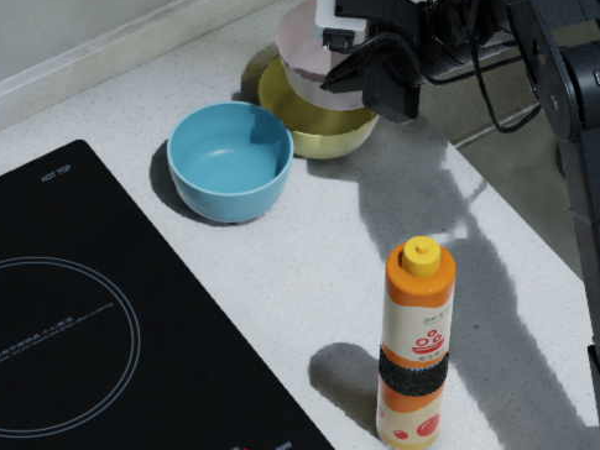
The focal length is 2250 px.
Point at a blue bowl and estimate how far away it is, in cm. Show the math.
Position in the image: (234, 161)
Edge pixels: (168, 161), (291, 161)
Size in the image = 291 - 168 = 123 px
Physical size ≈ 11.2 cm
Distance = focal length · physical size / size in the image = 2250 · 11.2 / 123 = 204.9 cm
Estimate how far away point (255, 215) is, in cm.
198.6
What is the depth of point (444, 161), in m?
2.047
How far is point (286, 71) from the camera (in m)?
1.992
